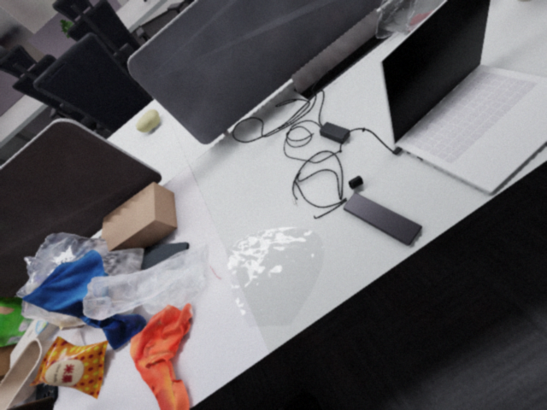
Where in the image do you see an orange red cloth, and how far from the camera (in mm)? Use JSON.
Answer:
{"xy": [150, 339], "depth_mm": 521}

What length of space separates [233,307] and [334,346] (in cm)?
80.0

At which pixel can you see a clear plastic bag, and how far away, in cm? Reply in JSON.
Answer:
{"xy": [53, 244], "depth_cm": 55.5}

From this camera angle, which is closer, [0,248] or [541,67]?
[541,67]

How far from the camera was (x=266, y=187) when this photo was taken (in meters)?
0.60

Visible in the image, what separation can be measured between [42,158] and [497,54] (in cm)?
126.2

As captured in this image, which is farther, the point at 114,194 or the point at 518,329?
the point at 518,329

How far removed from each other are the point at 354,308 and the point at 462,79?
1025 mm

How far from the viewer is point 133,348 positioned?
1.689ft

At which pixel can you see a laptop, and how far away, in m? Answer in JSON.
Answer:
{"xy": [508, 128], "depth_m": 0.409}

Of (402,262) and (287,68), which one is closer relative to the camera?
(287,68)

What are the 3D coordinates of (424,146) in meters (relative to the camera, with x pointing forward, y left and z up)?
(0.458, -0.366, 0.142)

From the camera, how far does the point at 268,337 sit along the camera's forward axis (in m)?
0.43

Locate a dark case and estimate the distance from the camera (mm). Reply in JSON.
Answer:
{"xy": [161, 251], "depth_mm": 636}

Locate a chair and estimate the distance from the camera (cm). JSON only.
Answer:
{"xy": [110, 88], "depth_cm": 133.9}

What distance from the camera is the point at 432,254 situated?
0.98 meters

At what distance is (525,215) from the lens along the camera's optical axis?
910 mm

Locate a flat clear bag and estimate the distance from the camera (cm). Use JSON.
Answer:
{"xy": [263, 270], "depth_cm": 49.3}

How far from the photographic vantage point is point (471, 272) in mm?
901

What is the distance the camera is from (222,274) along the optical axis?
1.751 feet

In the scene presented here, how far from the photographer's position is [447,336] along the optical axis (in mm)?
848

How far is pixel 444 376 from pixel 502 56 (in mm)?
1168

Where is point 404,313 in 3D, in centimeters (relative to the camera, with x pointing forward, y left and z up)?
(93.1, -64.7, -53.3)
